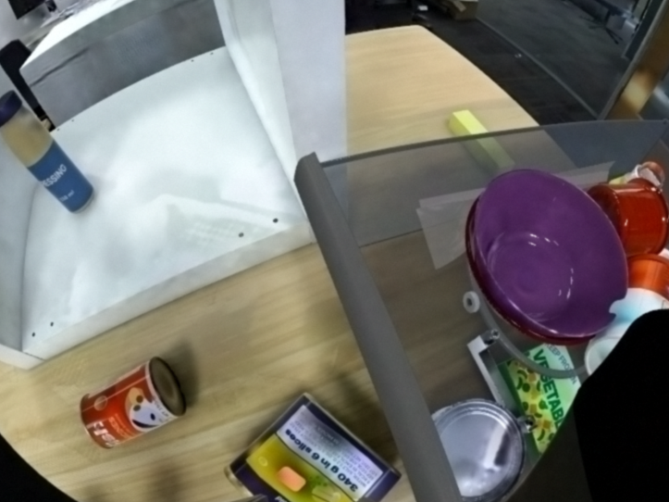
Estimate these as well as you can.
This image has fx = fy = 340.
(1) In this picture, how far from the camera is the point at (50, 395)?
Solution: Around 0.259 m.
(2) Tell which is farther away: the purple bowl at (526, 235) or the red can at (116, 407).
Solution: It's the purple bowl.
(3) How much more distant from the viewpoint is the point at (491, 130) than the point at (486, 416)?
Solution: Just about 0.195 m.
